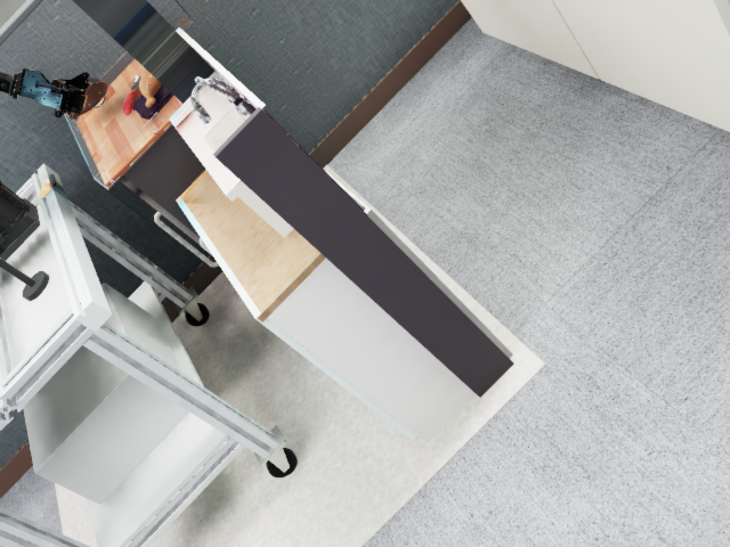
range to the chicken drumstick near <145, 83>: 1.55 metres
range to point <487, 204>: 1.71 metres
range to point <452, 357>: 1.36 metres
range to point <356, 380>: 1.32 metres
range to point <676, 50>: 1.29 metres
